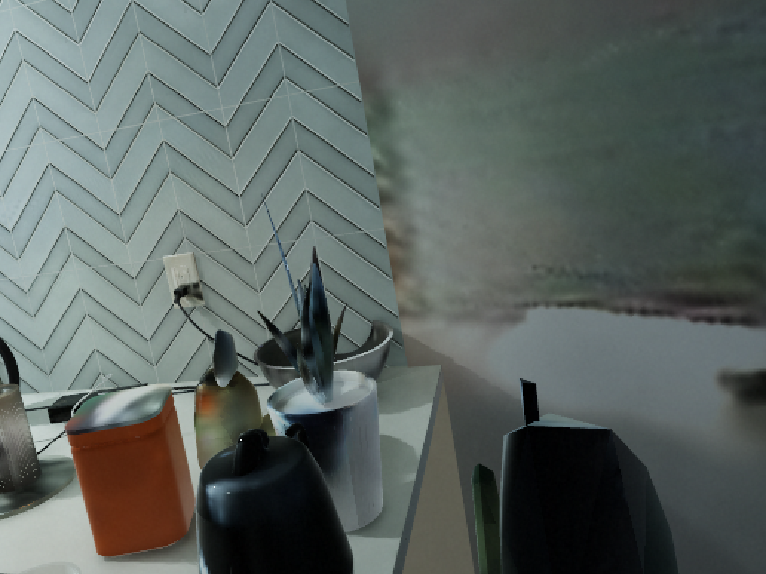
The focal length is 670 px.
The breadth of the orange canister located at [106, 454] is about 14.9 cm.
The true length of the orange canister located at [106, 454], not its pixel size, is 22.0 cm.
